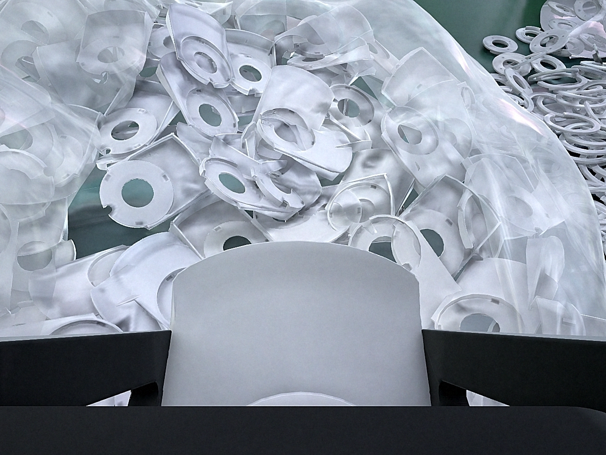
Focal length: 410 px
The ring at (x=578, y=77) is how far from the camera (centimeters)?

46.9 cm

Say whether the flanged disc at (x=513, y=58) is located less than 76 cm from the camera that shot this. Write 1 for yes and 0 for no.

1

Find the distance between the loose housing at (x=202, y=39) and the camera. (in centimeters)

37.5 cm

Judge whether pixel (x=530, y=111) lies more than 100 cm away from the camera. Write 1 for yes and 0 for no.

0

